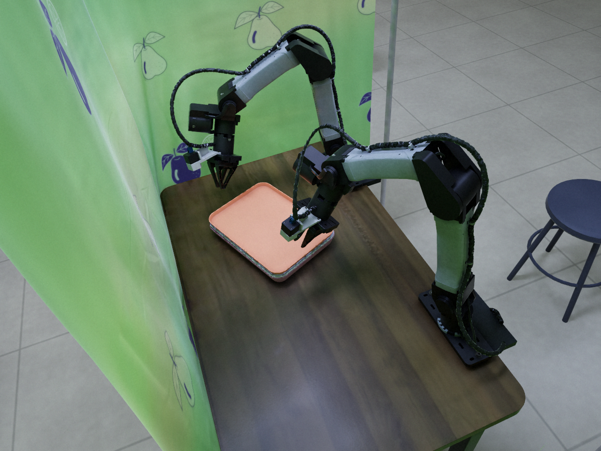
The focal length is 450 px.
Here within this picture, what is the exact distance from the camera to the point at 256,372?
996mm

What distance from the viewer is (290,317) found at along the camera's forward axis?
108.8cm

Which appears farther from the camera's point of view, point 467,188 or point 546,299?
point 546,299

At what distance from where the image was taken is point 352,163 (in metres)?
0.883

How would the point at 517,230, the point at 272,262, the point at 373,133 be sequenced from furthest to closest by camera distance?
the point at 373,133 > the point at 517,230 > the point at 272,262

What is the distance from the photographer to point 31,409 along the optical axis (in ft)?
5.778

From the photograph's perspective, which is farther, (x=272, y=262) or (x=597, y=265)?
(x=597, y=265)

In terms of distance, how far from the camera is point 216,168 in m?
1.247

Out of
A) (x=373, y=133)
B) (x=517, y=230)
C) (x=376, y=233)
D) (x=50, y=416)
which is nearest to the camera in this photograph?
(x=376, y=233)

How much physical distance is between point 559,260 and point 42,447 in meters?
2.252

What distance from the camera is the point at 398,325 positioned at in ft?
3.439

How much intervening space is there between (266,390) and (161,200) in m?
0.735

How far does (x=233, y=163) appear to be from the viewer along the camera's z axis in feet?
4.129

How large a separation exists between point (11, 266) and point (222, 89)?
5.866 feet

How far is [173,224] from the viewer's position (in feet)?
4.423

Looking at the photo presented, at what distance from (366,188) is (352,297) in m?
0.410

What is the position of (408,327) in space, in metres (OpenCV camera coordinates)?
(0.250, 0.236, 1.042)

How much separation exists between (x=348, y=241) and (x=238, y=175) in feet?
1.514

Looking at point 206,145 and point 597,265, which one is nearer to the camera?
point 206,145

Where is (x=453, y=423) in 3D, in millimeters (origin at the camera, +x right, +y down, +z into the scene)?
(300, 388, 887)

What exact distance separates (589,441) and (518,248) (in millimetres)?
861

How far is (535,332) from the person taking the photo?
1810 mm

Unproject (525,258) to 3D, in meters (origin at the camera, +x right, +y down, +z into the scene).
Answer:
(0.935, 0.138, 1.877)
